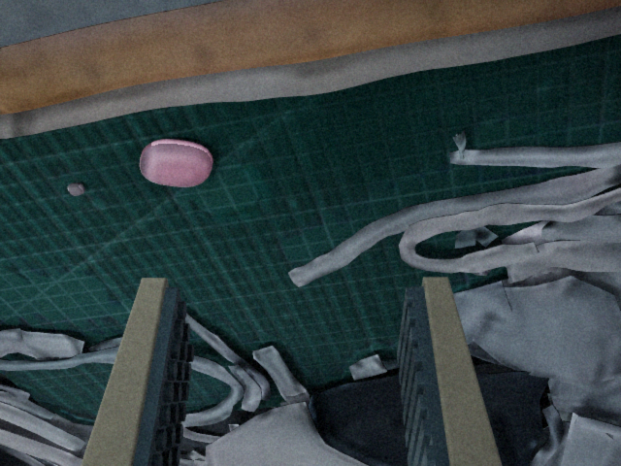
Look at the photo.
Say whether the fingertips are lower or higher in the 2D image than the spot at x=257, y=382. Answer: Higher
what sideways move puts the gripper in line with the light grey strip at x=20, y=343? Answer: Left: 134 millimetres
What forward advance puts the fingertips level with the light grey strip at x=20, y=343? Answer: 130 millimetres
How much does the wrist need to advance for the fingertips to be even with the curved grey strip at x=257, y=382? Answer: 136 millimetres
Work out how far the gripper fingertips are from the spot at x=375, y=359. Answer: 235 millimetres
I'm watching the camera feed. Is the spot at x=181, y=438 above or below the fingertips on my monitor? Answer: Below
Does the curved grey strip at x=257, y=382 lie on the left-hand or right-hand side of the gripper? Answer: Left
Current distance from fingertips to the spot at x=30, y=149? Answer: 160 millimetres
